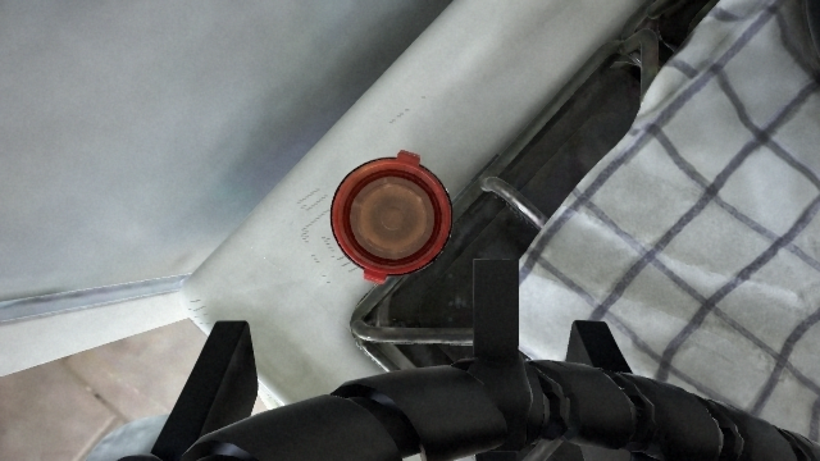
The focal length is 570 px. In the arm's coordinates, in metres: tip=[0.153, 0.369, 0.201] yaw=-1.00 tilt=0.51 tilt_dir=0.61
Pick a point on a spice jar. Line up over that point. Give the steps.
Spice jar: pixel (378, 231)
Where the gripper would land: (417, 277)
Gap right in the image ≈ -0.013 m
Gap up in the image ≈ 0.025 m
Image right, in the arm's axes = (cos(yaw), sin(yaw)) = (cos(-1.00), sin(-1.00)) = (0.540, -0.841)
Image up, in the arm's axes = (-sin(yaw), cos(yaw)) = (0.841, 0.540)
Move = gap right × image right + gap up × image up = -0.013 × (0.540, -0.841) + 0.025 × (0.841, 0.540) = (0.014, 0.024) m
New position = tip + move = (0.153, 0.369) + (0.014, 0.024) = (0.167, 0.393) m
Length of the move = √(0.014² + 0.024²) = 0.028 m
Already lined up (within 0.02 m)? 0.028 ≥ 0.02, so no
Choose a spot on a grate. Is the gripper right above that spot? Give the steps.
Grate: pixel (650, 50)
Where the gripper would land: (417, 277)
Gap right in the image ≈ 0.109 m
Gap up in the image ≈ 0.109 m
Image right, in the arm's axes = (cos(yaw), sin(yaw)) = (cos(-1.00), sin(-1.00)) = (0.540, -0.841)
Image up, in the arm's axes = (-sin(yaw), cos(yaw)) = (0.841, 0.540)
Move = gap right × image right + gap up × image up = 0.109 × (0.540, -0.841) + 0.109 × (0.841, 0.540) = (0.151, -0.033) m
New position = tip + move = (0.153, 0.369) + (0.151, -0.033) = (0.304, 0.336) m
Length of the move = √(0.151² + (-0.033)²) = 0.155 m
Lined up (within 0.02 m)? 0.155 ≥ 0.02, so no
